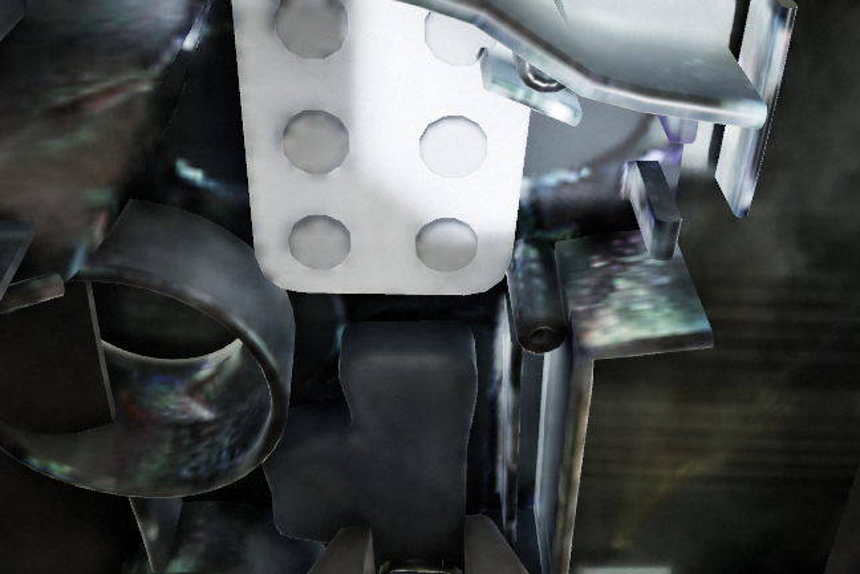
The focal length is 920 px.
From the hand's current position, the surface at x=785, y=492 is to the right.
The surface at x=650, y=485 is located 3.2cm from the end effector's fingertips.
Along the tool axis, the surface at x=856, y=461 sits beyond the tool tip by 0.7cm.
